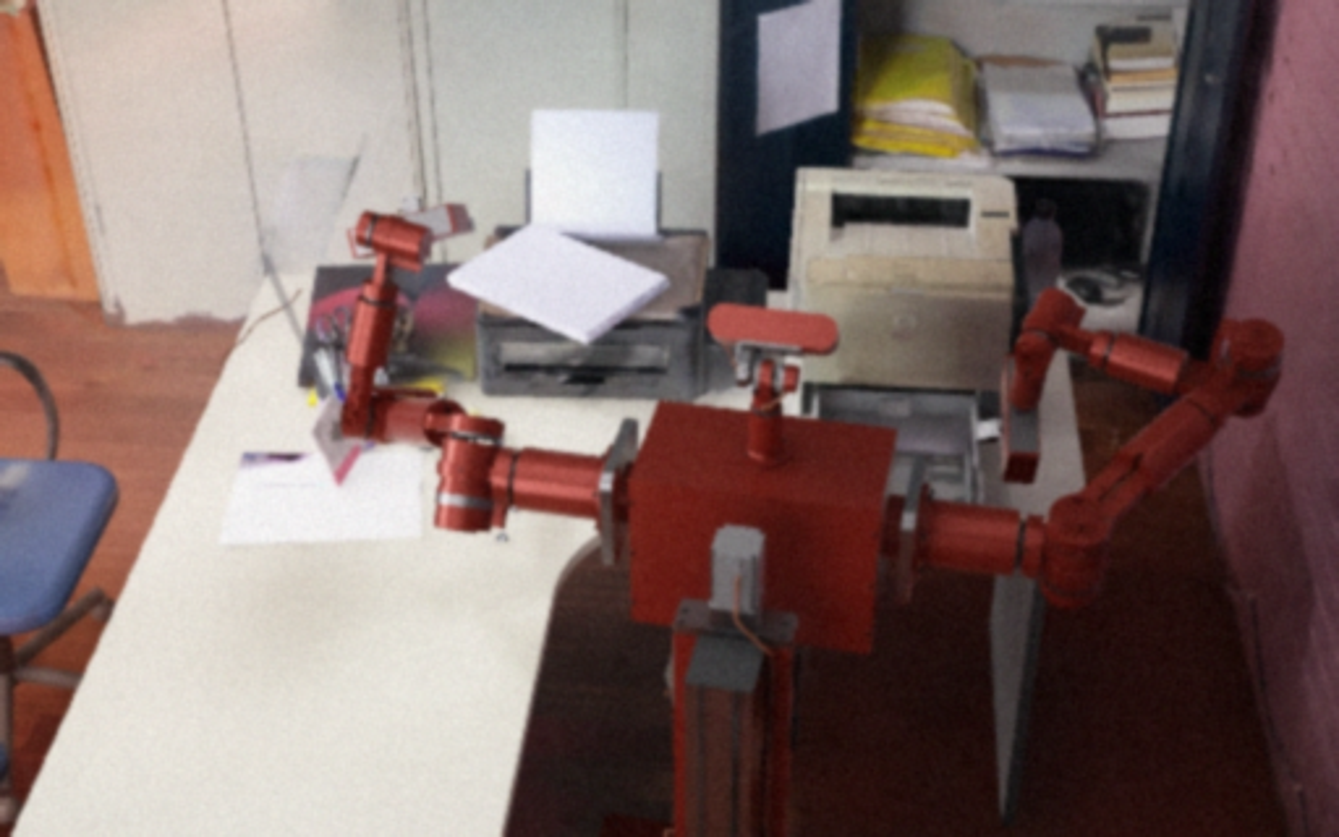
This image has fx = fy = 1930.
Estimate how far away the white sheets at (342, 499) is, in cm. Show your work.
Physical size ~ 29.9 cm
Opposite edges: (230, 499), (421, 499)
Size in pixels = 421 - 230 = 191 px
Depth = focal length * physical size / size in pixels = 1930 * 29.9 / 191 = 302.1 cm
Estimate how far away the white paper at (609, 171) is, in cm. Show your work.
Physical size ~ 21.8 cm
Opposite edges: (531, 170), (655, 173)
Size in pixels = sqrt((655 - 531)**2 + (173 - 170)**2) = 124 px
Depth = focal length * physical size / size in pixels = 1930 * 21.8 / 124 = 339.3 cm
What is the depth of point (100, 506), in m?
3.493
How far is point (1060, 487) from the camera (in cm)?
303.1
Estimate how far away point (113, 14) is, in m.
4.264
